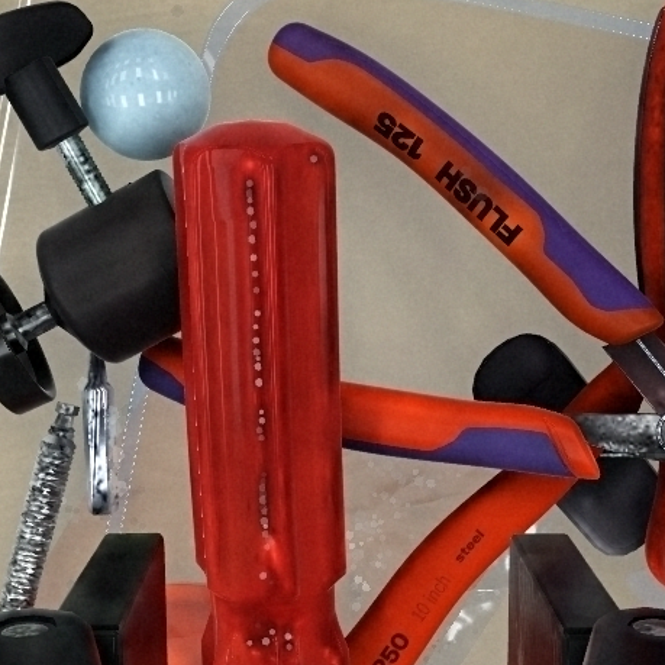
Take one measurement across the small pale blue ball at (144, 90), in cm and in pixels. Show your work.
Physical size ≈ 2.4 cm
Edges: (144, 29), (144, 160)
Apparent size = 160 - 29 = 131 px
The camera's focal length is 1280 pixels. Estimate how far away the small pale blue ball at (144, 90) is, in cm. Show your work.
Distance = focal length · physical size / apparent size = 1280 · 2.4 / 131 = 23.5 cm
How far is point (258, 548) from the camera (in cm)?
22.1
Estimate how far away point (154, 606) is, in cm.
14.8
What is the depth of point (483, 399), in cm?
25.1
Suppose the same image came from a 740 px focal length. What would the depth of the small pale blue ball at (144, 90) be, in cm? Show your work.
Distance = focal length · physical size / apparent size = 740 · 2.4 / 131 = 13.6 cm
